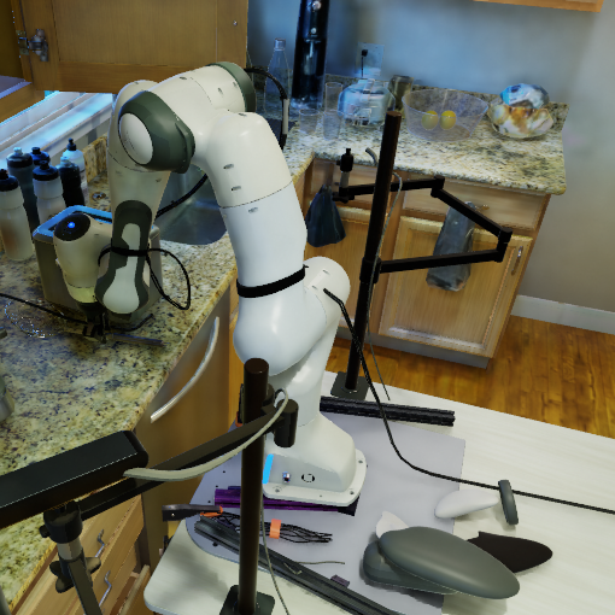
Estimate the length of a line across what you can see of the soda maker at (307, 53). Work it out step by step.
Real size ~ 13.0 cm
Edge pixels: (294, 52), (326, 55)
Size in pixels = sqrt((326 - 294)**2 + (55 - 52)**2) = 32 px
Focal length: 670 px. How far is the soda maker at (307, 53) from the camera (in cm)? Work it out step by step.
Depth = focal length * real size / size in pixels = 670 * 13.0 / 32 = 272.2 cm
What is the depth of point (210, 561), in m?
1.122
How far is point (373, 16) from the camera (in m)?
2.698
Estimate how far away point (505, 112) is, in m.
2.554
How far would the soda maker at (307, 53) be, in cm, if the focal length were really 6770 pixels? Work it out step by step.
Depth = focal length * real size / size in pixels = 6770 * 13.0 / 32 = 2750.3 cm
